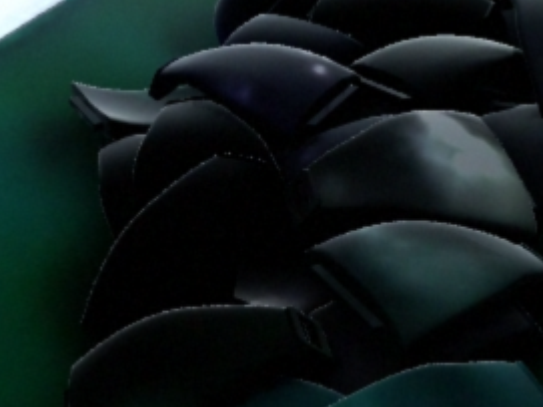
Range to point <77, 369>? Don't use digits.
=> Twenty-six centimetres
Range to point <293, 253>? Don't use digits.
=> Thirty centimetres
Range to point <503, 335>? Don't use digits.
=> Twenty-six centimetres
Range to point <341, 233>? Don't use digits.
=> Twenty-nine centimetres
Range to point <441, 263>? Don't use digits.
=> Twenty-six centimetres
